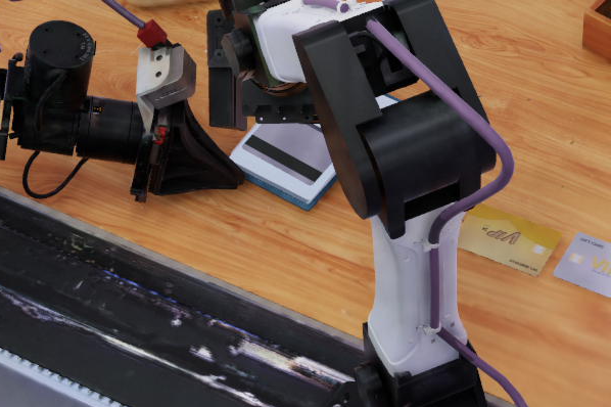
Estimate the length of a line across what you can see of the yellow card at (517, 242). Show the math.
Real size ≈ 8.5 cm
Edge pixels: (462, 222), (550, 255)
Size in pixels = √((550 - 462)² + (255 - 222)²) = 94 px
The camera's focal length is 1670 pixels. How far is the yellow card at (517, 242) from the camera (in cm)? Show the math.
Distance = focal length × real size / size in pixels = 1670 × 8.5 / 94 = 151.0 cm
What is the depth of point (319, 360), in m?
1.465
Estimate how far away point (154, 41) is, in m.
1.454
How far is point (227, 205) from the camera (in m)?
1.566
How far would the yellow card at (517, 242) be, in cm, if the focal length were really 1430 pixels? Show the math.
Distance = focal length × real size / size in pixels = 1430 × 8.5 / 94 = 129.3 cm
